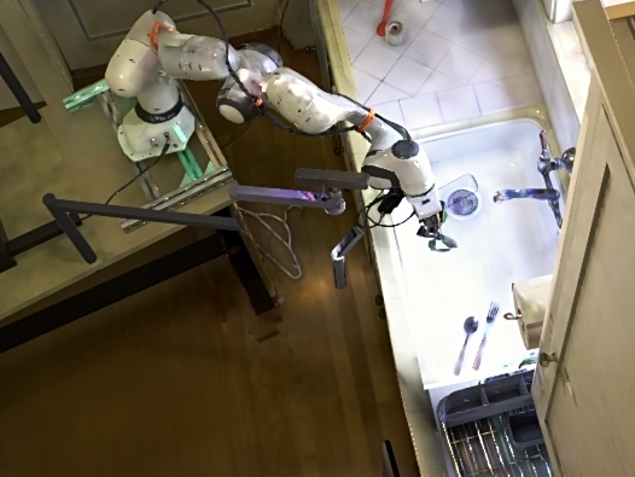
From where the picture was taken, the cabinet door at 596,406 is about 1.59m away.
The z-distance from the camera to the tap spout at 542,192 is 2.58m.
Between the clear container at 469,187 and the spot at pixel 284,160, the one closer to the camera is the clear container at 469,187.
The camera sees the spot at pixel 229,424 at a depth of 3.51m.
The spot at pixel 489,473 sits 2.41m from the camera.
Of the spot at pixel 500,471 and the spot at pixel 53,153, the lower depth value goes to the spot at pixel 500,471.
